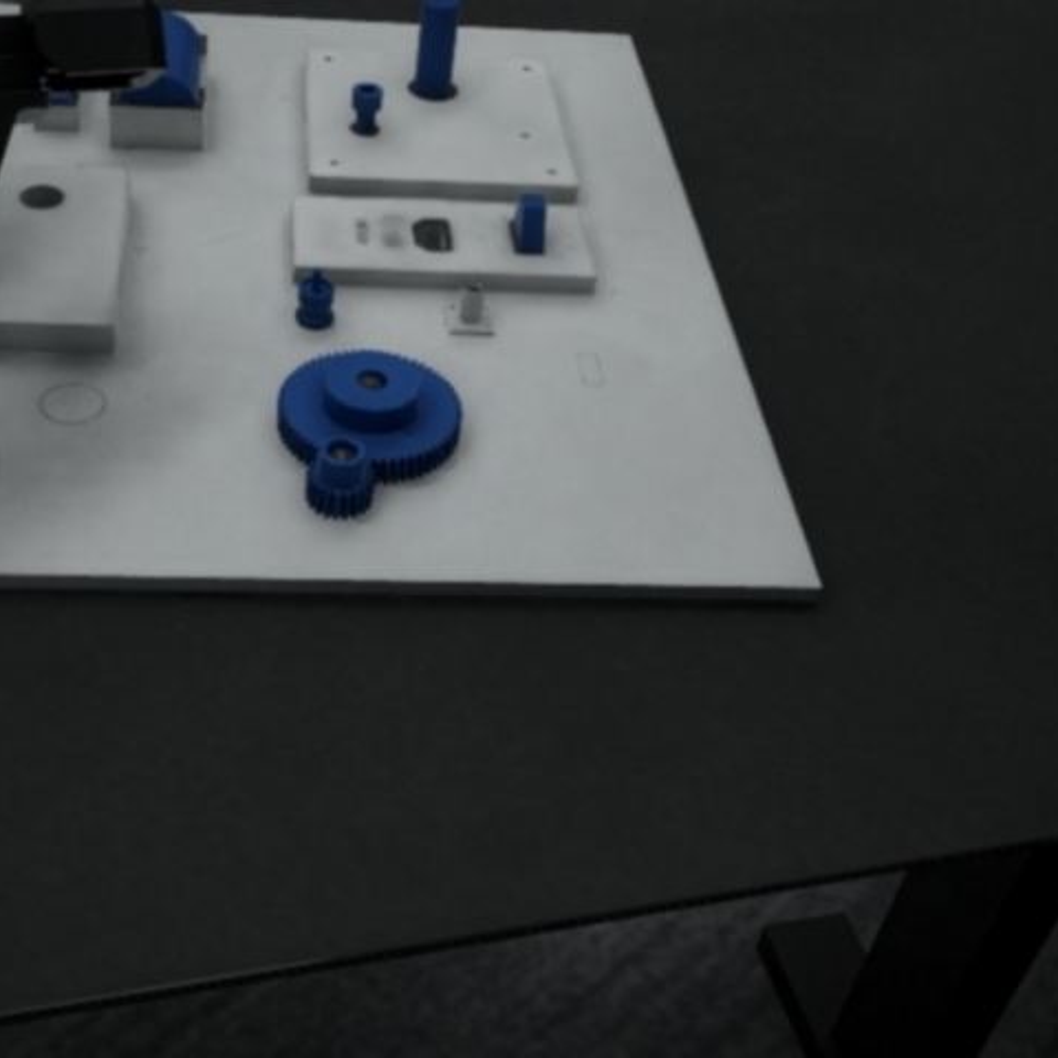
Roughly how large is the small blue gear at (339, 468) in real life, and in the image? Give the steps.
Real span: about 2.5 cm
Endpoints: (339, 436), (339, 515)
Span in the image = 515 - 436 = 79 px
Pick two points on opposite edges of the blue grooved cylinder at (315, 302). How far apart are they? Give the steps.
Real span: about 2.3 cm
Endpoints: (315, 268), (315, 330)
Span in the image = 330 - 268 = 62 px
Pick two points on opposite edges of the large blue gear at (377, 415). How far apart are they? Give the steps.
Real span: about 6.3 cm
Endpoints: (280, 388), (458, 438)
Span in the image = sqrt((458 - 280)^2 + (438 - 388)^2) = 185 px
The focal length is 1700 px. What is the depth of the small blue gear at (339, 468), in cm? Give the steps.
Distance = focal length * real span / span in the image = 1700 * 2.5 / 79 = 53.8 cm
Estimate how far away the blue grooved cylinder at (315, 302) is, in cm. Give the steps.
Distance = focal length * real span / span in the image = 1700 * 2.3 / 62 = 63.1 cm
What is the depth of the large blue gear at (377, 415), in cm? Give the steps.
Distance = focal length * real span / span in the image = 1700 * 6.3 / 185 = 57.9 cm
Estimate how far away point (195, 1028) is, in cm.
124.9
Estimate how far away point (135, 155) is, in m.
0.706
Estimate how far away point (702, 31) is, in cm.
85.2
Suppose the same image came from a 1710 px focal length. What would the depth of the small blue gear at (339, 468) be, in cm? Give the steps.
Distance = focal length * real span / span in the image = 1710 * 2.5 / 79 = 54.1 cm
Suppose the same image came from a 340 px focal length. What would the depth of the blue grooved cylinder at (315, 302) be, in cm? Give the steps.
Distance = focal length * real span / span in the image = 340 * 2.3 / 62 = 12.6 cm
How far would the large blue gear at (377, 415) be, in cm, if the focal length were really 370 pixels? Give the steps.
Distance = focal length * real span / span in the image = 370 * 6.3 / 185 = 12.6 cm
